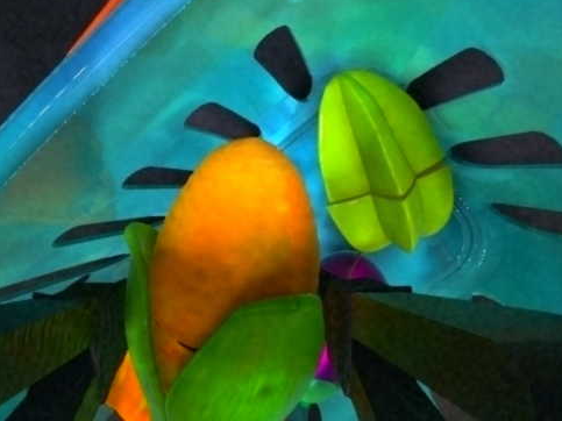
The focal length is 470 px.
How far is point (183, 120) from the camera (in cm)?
14.7
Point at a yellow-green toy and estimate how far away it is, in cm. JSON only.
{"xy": [375, 137], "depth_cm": 16.8}
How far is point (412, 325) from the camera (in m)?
0.069
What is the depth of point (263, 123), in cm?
19.9
